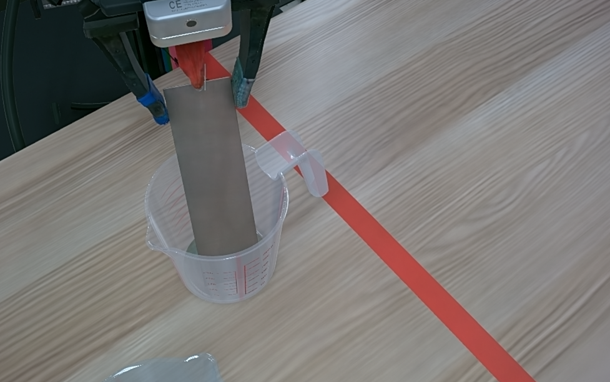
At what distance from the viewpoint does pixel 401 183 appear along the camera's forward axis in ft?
1.963

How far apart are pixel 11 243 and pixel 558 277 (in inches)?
16.35

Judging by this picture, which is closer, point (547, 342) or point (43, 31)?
point (547, 342)

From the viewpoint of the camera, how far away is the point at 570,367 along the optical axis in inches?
20.07

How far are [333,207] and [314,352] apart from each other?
12.3 cm

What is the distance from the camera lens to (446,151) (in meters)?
0.618

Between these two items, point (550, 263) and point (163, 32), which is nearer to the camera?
point (163, 32)

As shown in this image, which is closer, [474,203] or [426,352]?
[426,352]

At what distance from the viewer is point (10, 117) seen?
0.619m

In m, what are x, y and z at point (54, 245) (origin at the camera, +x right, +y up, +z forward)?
(-0.192, -0.042, 0.563)

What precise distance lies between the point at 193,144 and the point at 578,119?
347mm

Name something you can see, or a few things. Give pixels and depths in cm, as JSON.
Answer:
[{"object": "metal strip", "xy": [215, 220], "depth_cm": 51.6}]

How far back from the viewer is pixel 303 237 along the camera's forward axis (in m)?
0.568

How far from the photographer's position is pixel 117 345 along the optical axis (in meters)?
0.516

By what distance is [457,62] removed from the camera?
2.221 feet

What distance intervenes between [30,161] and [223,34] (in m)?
0.307

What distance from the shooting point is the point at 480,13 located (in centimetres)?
71.5

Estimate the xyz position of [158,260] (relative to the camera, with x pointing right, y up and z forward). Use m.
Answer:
(-0.111, -0.052, 0.556)
